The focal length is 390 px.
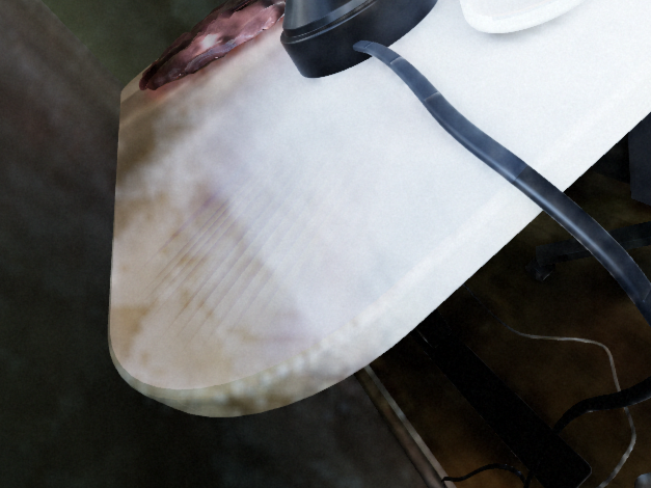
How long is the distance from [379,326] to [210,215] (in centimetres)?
10.1

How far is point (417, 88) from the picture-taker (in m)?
0.110

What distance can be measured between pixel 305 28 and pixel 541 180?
153 millimetres

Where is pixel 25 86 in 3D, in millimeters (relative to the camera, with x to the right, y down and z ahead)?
(-310, -166, 461)

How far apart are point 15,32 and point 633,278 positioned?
779mm

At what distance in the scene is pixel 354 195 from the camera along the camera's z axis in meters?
0.117

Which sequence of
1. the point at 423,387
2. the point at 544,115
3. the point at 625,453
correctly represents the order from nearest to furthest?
the point at 544,115 < the point at 625,453 < the point at 423,387

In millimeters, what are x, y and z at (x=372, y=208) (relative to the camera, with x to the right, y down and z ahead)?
(14, -10, 108)

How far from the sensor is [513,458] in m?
0.652

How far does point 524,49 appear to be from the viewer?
11.8cm

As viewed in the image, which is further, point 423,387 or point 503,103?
point 423,387

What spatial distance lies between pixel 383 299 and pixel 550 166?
50mm

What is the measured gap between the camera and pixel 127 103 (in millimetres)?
522

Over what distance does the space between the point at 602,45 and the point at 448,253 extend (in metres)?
0.077

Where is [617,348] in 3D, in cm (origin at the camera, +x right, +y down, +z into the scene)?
(55.5, 19.8, 66.1)

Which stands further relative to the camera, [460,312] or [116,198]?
[460,312]

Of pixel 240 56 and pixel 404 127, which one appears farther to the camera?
pixel 240 56

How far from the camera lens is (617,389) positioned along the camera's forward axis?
2.031 feet

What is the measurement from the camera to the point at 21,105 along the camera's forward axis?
0.407 metres

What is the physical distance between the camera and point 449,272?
3.43 inches

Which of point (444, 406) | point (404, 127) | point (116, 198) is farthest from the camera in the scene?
point (444, 406)

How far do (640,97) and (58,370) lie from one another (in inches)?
9.43

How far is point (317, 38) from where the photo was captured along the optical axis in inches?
7.28
